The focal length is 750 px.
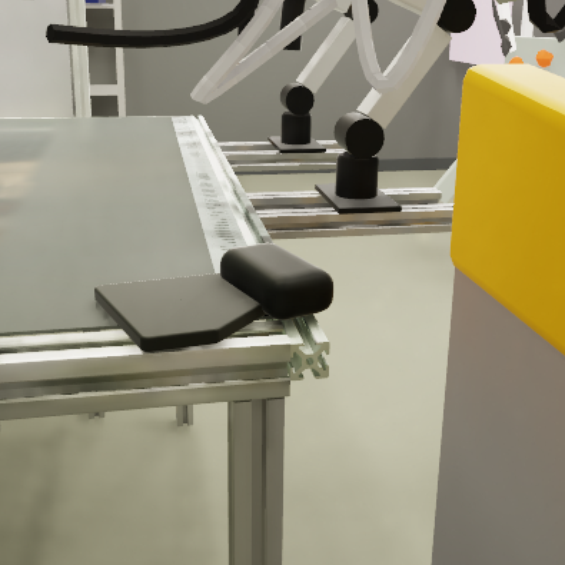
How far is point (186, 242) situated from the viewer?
2.550ft

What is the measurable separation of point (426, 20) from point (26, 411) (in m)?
0.415

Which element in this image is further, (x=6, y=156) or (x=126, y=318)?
(x=6, y=156)

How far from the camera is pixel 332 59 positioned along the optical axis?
126.1cm

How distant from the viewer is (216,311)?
0.576 meters

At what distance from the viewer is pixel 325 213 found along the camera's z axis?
903 millimetres

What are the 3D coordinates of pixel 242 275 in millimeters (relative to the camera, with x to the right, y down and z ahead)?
(-32, -6, 610)

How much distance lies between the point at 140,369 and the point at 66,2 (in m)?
1.274

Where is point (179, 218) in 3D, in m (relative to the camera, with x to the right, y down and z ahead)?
(-0.118, -0.074, 0.863)

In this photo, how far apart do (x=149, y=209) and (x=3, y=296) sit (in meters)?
0.293

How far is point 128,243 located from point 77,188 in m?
0.265

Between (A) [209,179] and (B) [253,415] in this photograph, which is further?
(A) [209,179]

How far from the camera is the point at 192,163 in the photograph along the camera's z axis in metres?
1.151

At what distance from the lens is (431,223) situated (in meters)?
0.940

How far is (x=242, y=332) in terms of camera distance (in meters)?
0.580

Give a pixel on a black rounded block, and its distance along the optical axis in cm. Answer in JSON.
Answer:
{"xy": [308, 293], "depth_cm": 58.2}

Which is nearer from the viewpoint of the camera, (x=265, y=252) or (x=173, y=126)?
(x=265, y=252)

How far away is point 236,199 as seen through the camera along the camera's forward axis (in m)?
0.999
